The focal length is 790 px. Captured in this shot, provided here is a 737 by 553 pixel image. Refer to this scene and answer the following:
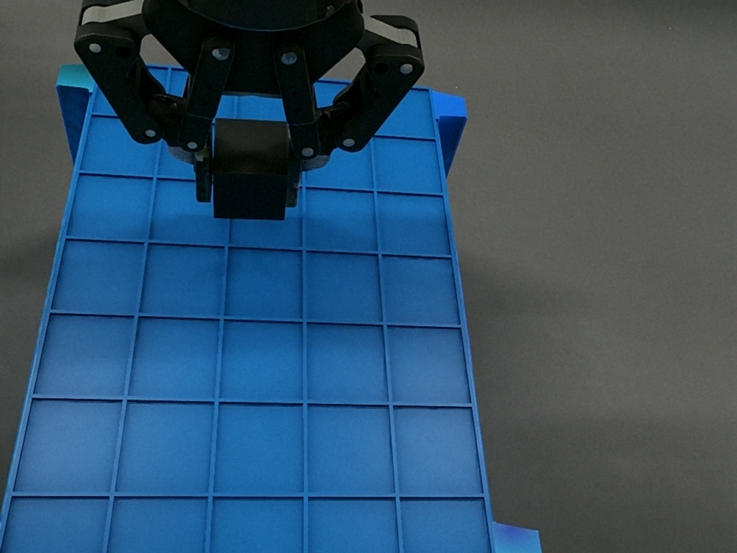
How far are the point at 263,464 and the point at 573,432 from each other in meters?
0.28

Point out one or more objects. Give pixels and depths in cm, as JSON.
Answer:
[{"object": "black cube", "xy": [243, 171], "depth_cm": 36.7}]

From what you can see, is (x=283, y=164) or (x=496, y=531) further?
(x=283, y=164)

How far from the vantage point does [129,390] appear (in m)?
0.36

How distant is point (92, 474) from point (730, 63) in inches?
30.12

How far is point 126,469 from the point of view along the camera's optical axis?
0.34m

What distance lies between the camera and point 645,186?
2.317 ft

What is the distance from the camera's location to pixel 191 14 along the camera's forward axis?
293 mm

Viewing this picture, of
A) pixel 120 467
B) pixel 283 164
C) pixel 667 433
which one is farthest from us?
pixel 667 433

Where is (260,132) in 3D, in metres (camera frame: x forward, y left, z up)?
(0.382, 0.052, 0.069)

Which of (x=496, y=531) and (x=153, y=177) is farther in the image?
(x=153, y=177)

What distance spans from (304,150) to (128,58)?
84 millimetres

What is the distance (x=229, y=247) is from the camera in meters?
0.41

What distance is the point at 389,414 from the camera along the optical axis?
37.4 cm

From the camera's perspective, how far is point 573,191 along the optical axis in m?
0.69

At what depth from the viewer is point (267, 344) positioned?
38.7 cm

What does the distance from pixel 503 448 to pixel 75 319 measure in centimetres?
29.8

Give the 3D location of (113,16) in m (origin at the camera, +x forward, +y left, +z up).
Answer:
(0.301, 0.097, 0.099)
